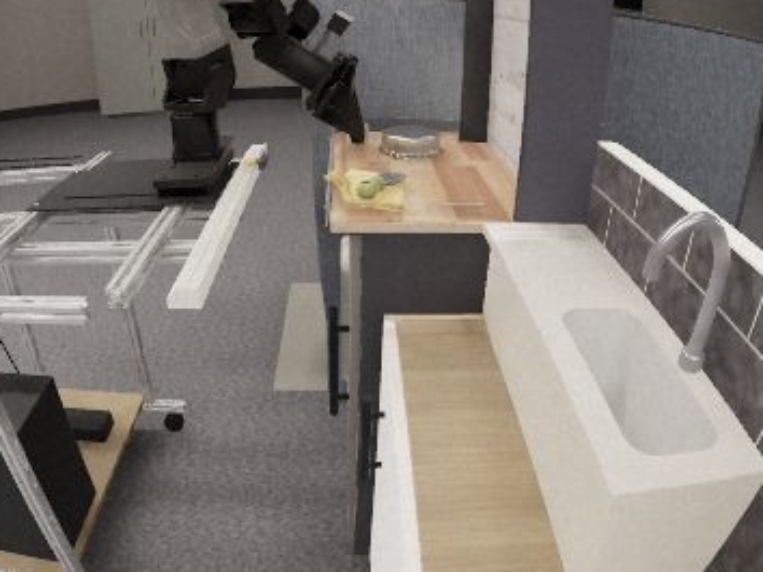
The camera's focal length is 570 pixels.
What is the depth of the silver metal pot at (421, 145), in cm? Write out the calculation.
Actual size ≈ 8.3 cm
Opposite edges: (382, 142), (439, 142)
Size in pixels = 439 − 382 = 57 px
Depth = focal length × actual size / size in pixels = 570 × 8.3 / 57 = 83.0 cm
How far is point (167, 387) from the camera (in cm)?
130.1
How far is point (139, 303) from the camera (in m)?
1.647
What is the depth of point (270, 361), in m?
1.386
